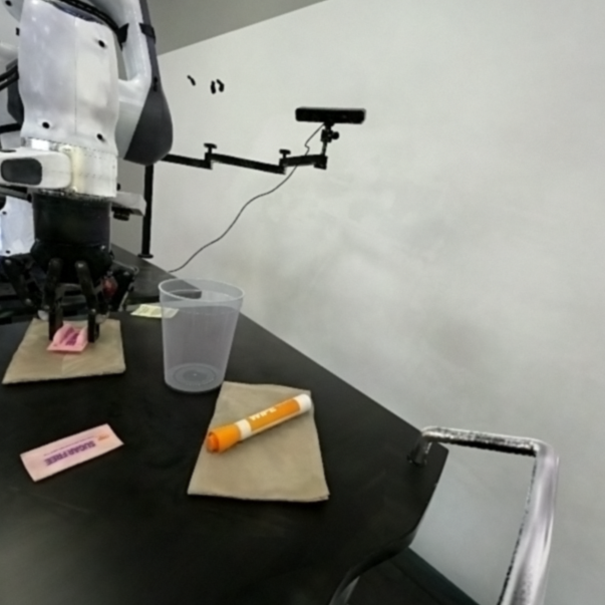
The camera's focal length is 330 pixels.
1. Which is farther out, the pink packet at (69, 342) or the clear cup at (213, 314)?
[A] the clear cup
[B] the pink packet
[B]
2. Please tell me whether the tan paper at (30, 361) or the orange marker at (252, 427) is farther from the camera.
[A] the orange marker
[B] the tan paper
[B]
3. Is the point at (157, 243) more remote from the camera than the point at (351, 265)?
[A] Yes
[B] No
[A]
4. From the camera, how far is the point at (240, 61)?
[A] 2220 mm
[B] 1492 mm
[C] 4919 mm
[D] 3305 mm
[B]
5. Give me the difference in range between the point at (557, 467) and the point at (531, 603), the first being farther.
[A] 499 mm
[B] 159 mm
[C] 90 mm
[D] 282 mm
[C]
6. How far from the camera would you say the point at (296, 161) is?
[A] 567 mm
[B] 943 mm
[B]
7. What distance is the point at (554, 286) from the camera at?
[A] 843 mm
[B] 3754 mm
[C] 7923 mm
[D] 1779 mm
[A]
